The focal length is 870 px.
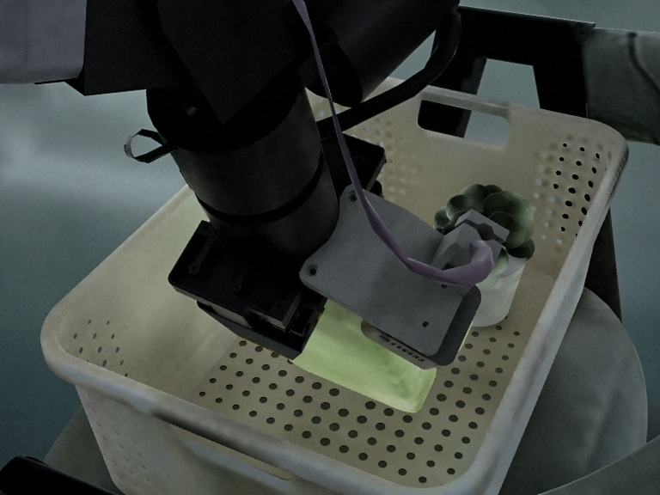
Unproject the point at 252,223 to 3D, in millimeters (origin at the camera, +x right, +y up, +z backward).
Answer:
(-31, 10, -352)

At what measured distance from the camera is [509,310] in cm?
68.3

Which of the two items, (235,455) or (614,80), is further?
(614,80)

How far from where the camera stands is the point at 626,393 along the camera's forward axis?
0.618 meters

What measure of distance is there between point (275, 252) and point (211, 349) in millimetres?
296

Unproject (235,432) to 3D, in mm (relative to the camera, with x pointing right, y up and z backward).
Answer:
(-46, -90, -422)

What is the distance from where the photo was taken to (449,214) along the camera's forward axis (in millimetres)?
632

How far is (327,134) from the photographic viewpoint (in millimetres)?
355

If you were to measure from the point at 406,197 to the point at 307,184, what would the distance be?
410mm

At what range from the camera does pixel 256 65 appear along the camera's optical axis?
275mm

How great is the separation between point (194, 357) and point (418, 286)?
0.299 metres

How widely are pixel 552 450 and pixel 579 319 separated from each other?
0.434 feet

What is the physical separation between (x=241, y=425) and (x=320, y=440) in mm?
175

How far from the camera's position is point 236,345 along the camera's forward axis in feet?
2.172

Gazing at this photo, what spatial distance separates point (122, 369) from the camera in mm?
560

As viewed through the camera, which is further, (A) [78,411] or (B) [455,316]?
(A) [78,411]

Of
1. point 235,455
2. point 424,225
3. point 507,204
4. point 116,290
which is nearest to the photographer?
point 424,225

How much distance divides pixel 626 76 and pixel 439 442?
290 millimetres

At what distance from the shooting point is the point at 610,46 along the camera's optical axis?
61.6 cm

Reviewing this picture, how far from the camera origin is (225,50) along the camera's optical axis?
0.265 meters

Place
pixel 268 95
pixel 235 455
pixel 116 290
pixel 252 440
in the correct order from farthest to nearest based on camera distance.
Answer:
1. pixel 235 455
2. pixel 116 290
3. pixel 252 440
4. pixel 268 95

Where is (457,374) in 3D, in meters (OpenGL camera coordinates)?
(0.093, -0.092, -0.633)

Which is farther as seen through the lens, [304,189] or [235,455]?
[235,455]
